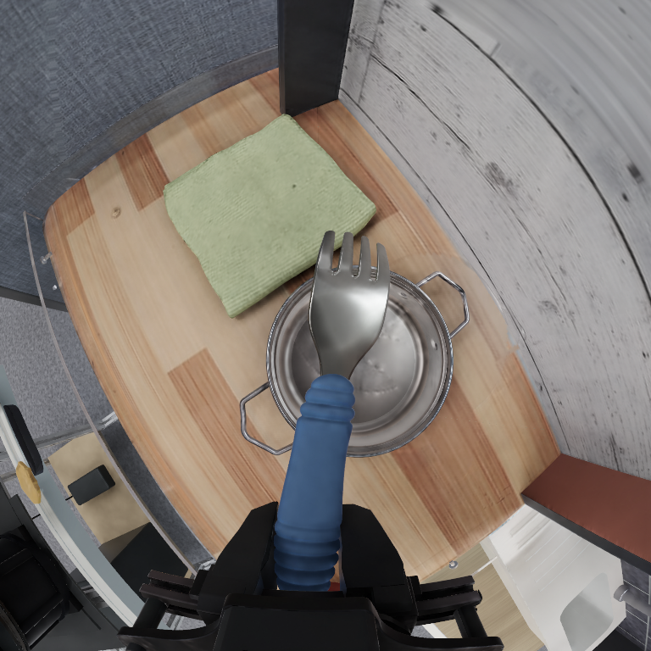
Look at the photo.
> pixel [325, 393] vs pixel [133, 253], which is further away
Tell me briefly.
Given pixel [325, 393] and pixel [133, 253], the farther one from the lens is pixel [133, 253].
> depth from camera for the green cloth @ [286, 216]
Measure in centimeters. Tell me briefly.
The distance from the camera to the green cloth @ [286, 216] is 18.7 cm.
> Determine whether the blue-handled utensil @ [307, 527] is positioned at a distance of less than 4 cm from the camera.
no
> In terms of distance from the camera, by what margin does pixel [121, 523] exceed pixel [377, 172]? Measure in centimeters. Tell me briefly.
Depth-wise, pixel [121, 523] exceeds pixel [377, 172] by 41.8 cm.
> need distance the blue-handled utensil @ [307, 527] to the green cloth @ [286, 216]
Measure in centimeters. Tell me briefly.
The distance separating the blue-handled utensil @ [307, 527] and the green cloth @ [286, 216] is roughly 16.1 cm.
> Please tell me the depth of pixel [255, 310] as seen from the camera. Measure in centimeters. Tell me briefly.
From where the picture was taken, pixel [255, 310] is about 19.1 cm away.
> Is pixel [425, 236] more distant from the camera than 42 cm?
no
> Quick one: depth of pixel [262, 602]? Measure in centimeters. Tell me briefly.
The distance between the lens and pixel [262, 602] is 4.4 cm.
